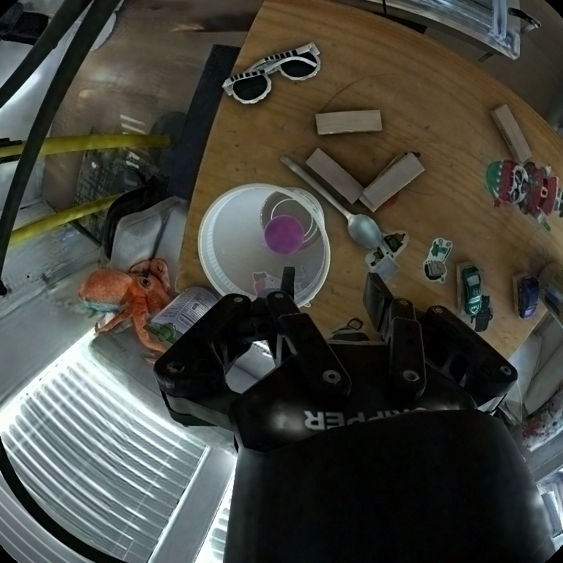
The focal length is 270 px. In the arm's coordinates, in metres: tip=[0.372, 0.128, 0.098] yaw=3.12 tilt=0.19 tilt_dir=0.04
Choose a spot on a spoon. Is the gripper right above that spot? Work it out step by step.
Spoon: at (364, 229)
Going straight down, the gripper lands at: (338, 221)
Offset right in the picture ~ 0.034 m
Offset up in the picture ~ -0.003 m
Picture right, in the arm's axes = (cos(yaw), sin(yaw)) = (cos(3.12), sin(3.12)) = (-1.000, 0.022)
Picture up, in the arm's axes = (-sin(yaw), cos(yaw)) = (-0.022, -1.000)
Move = offset right * picture right + offset up * picture up = 0.034 * (-1.000, 0.022) + (-0.003) * (-0.022, -1.000) = (-0.034, 0.004) m
Goal = tip + move = (0.372, 0.128) + (-0.034, 0.004) = (0.338, 0.132) m
Distance to move = sqrt((-0.034)**2 + 0.004**2) = 0.034 m
Lined up (within 0.02 m)? 0.034 >= 0.02, so no
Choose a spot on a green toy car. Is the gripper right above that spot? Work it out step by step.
Green toy car: at (471, 293)
Going straight down, the gripper lands at: (338, 221)
Offset right in the picture ~ 0.193 m
Offset up in the picture ~ -0.055 m
Picture right, in the arm's axes = (cos(yaw), sin(yaw)) = (cos(3.12), sin(3.12)) = (-1.000, 0.022)
Picture up, in the arm's axes = (-sin(yaw), cos(yaw)) = (-0.022, -1.000)
Move = offset right * picture right + offset up * picture up = 0.193 * (-1.000, 0.022) + (-0.055) * (-0.022, -1.000) = (-0.192, 0.059) m
Goal = tip + move = (0.372, 0.128) + (-0.192, 0.059) = (0.180, 0.187) m
Distance to move = sqrt((-0.192)**2 + 0.059**2) = 0.201 m
Lined up (within 0.02 m)? 0.201 >= 0.02, so no
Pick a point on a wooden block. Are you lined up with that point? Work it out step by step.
Wooden block: at (367, 120)
Going straight down, the gripper lands at: (338, 221)
Offset right in the picture ~ 0.023 m
Offset up in the picture ~ 0.131 m
Picture right, in the arm's axes = (cos(yaw), sin(yaw)) = (cos(3.12), sin(3.12)) = (-1.000, 0.022)
Picture up, in the arm's axes = (-sin(yaw), cos(yaw)) = (-0.022, -1.000)
Move = offset right * picture right + offset up * picture up = 0.023 * (-1.000, 0.022) + 0.131 * (-0.022, -1.000) = (-0.026, -0.130) m
Goal = tip + move = (0.372, 0.128) + (-0.026, -0.130) = (0.346, -0.002) m
Distance to move = sqrt((-0.026)**2 + (-0.130)**2) = 0.133 m
Lined up (within 0.02 m)? 0.133 >= 0.02, so no
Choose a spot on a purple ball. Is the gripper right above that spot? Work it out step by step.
Purple ball: at (282, 232)
Going straight down, the gripper lands at: (338, 221)
Offset right in the picture ~ -0.061 m
Offset up in the picture ~ -0.008 m
Picture right, in the arm's axes = (cos(yaw), sin(yaw)) = (cos(3.12), sin(3.12)) = (-1.000, 0.022)
Picture up, in the arm's axes = (-sin(yaw), cos(yaw)) = (-0.022, -1.000)
Move = offset right * picture right + offset up * picture up = -0.061 * (-1.000, 0.022) + (-0.008) * (-0.022, -1.000) = (0.061, 0.007) m
Goal = tip + move = (0.372, 0.128) + (0.061, 0.007) = (0.433, 0.135) m
Distance to move = sqrt(0.061**2 + 0.007**2) = 0.061 m
Lined up (within 0.02 m)? 0.061 >= 0.02, so no
